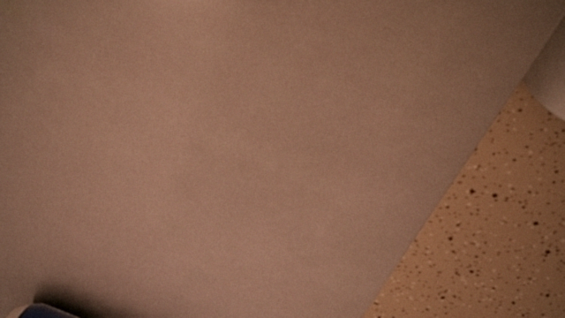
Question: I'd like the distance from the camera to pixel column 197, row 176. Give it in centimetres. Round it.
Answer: about 30 cm

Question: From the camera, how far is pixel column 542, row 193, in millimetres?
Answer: about 1298 mm

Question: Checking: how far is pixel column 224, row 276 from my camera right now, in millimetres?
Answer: about 341 mm

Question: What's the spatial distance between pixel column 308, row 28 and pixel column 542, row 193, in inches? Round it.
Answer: about 46 in

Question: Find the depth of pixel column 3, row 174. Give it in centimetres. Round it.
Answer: about 33 cm

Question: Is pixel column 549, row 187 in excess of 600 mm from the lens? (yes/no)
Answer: yes

